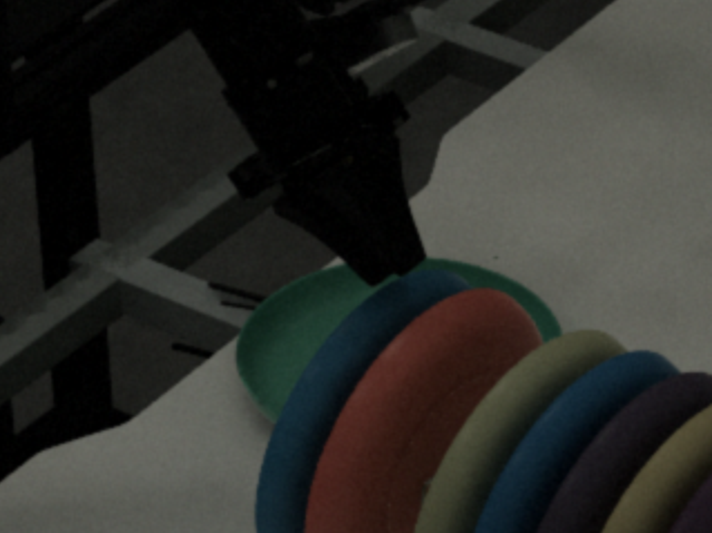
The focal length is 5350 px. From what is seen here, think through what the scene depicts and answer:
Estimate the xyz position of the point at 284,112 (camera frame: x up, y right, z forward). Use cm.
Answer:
(8.4, -3.9, 290.5)

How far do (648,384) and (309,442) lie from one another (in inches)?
7.51

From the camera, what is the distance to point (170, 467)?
10.417ft

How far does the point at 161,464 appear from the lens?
10.424 ft

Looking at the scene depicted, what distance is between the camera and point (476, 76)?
3.620m

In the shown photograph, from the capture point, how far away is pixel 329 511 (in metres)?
2.939

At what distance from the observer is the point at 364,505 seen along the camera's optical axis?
9.662 ft

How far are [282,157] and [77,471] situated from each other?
343 mm

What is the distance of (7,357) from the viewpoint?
3323mm

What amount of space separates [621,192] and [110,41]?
34.2cm

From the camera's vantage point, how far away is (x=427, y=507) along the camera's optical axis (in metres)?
2.893

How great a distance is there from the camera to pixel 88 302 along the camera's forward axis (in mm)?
3373

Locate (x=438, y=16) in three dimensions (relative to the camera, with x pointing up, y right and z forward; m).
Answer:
(0.170, 0.056, 3.646)

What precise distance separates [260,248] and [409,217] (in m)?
1.796

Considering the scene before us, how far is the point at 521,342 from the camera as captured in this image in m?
3.003

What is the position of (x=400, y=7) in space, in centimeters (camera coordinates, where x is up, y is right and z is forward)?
(14.2, 2.5, 294.6)
